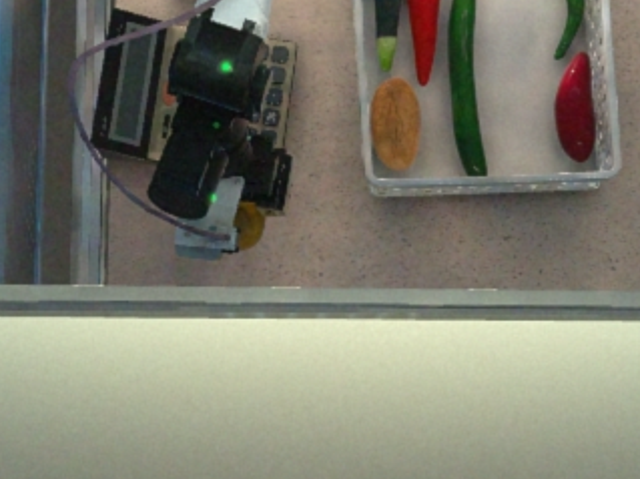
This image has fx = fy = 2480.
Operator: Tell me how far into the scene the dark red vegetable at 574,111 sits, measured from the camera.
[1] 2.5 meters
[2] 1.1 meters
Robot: [1]
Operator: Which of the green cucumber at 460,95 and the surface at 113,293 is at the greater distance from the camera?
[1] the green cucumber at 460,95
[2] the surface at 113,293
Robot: [1]
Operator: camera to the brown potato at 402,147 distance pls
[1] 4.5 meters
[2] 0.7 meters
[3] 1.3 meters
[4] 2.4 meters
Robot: [4]
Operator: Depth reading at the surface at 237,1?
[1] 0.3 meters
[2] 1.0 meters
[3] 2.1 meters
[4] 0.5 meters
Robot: [3]
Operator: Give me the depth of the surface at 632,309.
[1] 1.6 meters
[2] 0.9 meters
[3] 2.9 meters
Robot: [1]
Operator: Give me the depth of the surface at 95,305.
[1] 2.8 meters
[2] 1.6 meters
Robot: [2]
